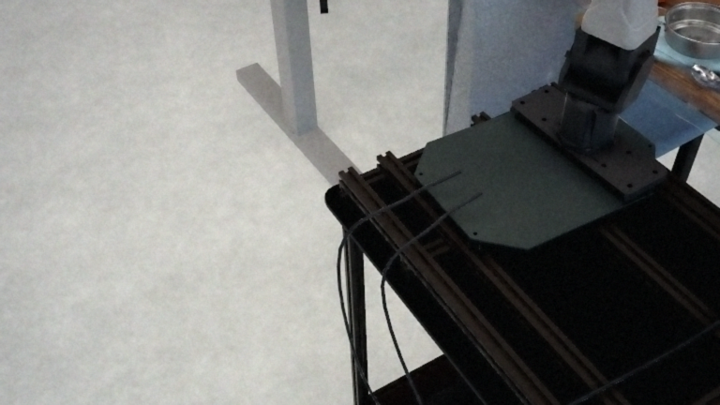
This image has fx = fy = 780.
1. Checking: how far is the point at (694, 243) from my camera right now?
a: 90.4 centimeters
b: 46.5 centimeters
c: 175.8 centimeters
a
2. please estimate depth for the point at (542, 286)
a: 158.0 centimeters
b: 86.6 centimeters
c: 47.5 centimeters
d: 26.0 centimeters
b
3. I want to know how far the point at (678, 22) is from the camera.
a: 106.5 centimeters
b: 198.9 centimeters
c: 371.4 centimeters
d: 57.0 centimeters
a
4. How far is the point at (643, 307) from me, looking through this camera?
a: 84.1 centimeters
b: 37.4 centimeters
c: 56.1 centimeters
a
